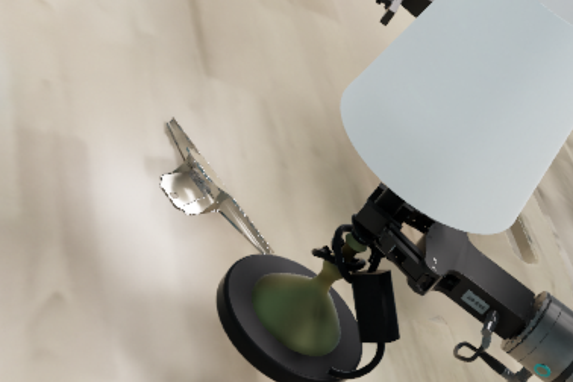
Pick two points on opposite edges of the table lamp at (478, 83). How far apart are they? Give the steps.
Real size: about 13.7 cm
Edge pixels: (415, 19), (554, 159)
Size in the image = sqrt((554 - 415)^2 + (159 - 19)^2) = 197 px
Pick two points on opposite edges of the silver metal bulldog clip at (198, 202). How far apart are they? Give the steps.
Real size: about 5.0 cm
Edge pixels: (185, 213), (224, 184)
Size in the image = sqrt((224 - 185)^2 + (213 - 184)^2) = 49 px
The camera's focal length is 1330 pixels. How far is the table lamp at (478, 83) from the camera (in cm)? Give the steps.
Depth = focal length * real size / size in the image = 1330 * 13.7 / 197 = 92.5 cm
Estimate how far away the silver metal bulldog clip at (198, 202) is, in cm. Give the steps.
Depth = focal length * real size / size in the image = 1330 * 5.0 / 49 = 135.7 cm
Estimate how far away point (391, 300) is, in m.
1.031
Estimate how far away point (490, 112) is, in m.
0.883
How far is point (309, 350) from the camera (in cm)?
106.1
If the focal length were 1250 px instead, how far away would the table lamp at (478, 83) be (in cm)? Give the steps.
Depth = focal length * real size / size in the image = 1250 * 13.7 / 197 = 86.9 cm
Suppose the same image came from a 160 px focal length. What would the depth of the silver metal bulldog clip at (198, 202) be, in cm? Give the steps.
Depth = focal length * real size / size in the image = 160 * 5.0 / 49 = 16.3 cm
